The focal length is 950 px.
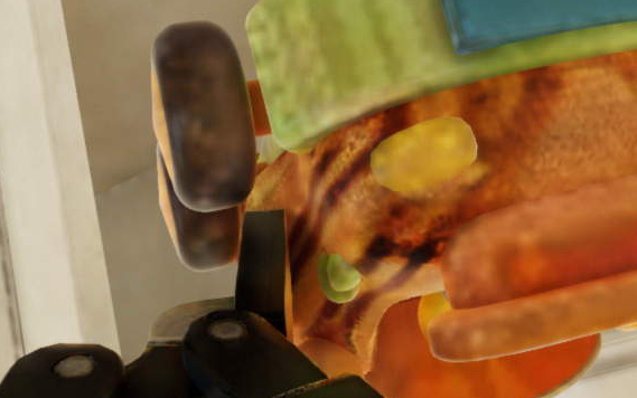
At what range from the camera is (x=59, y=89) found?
19.07 inches

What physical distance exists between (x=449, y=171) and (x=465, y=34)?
1.7 cm

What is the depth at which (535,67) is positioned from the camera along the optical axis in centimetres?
12.0

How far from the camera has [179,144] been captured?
0.450 feet

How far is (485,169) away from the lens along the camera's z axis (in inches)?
4.68

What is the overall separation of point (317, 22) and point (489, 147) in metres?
0.027

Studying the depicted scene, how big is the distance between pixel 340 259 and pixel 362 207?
1.6 centimetres

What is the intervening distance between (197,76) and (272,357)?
45mm

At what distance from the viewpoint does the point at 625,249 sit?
0.120m

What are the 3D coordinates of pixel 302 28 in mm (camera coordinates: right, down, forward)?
(-2, -22, 124)

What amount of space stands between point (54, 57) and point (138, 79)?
0.296m

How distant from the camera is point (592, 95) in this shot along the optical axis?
12.1 cm

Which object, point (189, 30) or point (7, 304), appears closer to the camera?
point (189, 30)

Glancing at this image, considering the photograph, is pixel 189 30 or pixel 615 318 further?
pixel 189 30

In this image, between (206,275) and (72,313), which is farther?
(206,275)

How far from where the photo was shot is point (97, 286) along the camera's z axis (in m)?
0.460

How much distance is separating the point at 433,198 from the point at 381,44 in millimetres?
21

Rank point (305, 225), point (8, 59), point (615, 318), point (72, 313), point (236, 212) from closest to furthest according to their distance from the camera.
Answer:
point (615, 318) < point (305, 225) < point (236, 212) < point (72, 313) < point (8, 59)

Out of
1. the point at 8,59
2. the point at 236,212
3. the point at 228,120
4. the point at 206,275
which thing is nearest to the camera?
the point at 228,120

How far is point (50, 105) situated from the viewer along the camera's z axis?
47.6 cm

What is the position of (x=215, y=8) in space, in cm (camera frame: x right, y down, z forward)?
(-7.6, -14.0, 69.7)

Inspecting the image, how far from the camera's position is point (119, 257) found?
3.311ft

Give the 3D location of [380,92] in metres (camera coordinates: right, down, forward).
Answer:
(0.008, -0.013, 0.119)
